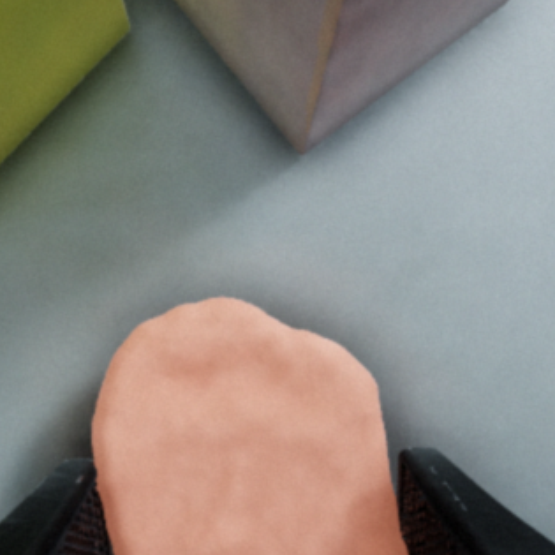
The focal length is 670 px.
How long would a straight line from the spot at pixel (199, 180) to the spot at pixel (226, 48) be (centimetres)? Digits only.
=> 2.7
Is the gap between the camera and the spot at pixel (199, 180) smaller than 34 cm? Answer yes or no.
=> yes
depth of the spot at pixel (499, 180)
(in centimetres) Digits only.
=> 14.7
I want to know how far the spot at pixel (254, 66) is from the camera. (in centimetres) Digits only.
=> 13.3
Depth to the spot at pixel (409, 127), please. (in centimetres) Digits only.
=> 14.8
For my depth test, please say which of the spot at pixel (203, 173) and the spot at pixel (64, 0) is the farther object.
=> spot at pixel (203, 173)
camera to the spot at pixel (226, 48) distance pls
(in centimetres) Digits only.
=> 14.0
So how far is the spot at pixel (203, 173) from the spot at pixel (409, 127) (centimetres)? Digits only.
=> 4.6
